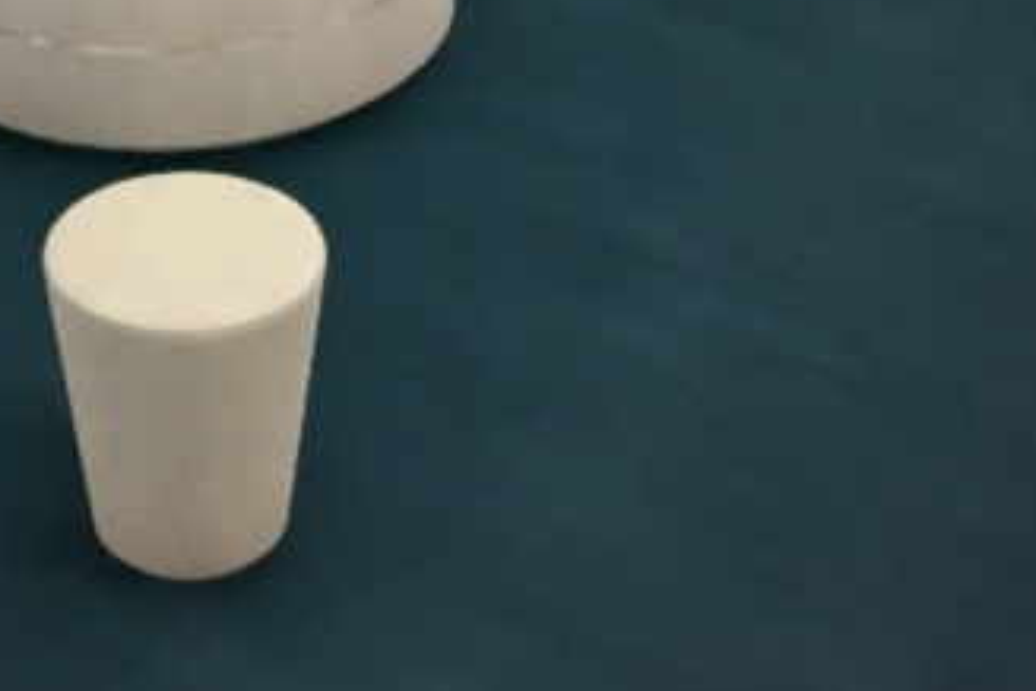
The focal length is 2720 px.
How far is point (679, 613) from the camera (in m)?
0.203
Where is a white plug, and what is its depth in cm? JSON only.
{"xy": [226, 340], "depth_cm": 19.2}
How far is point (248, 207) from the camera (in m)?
0.205
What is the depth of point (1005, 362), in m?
0.229
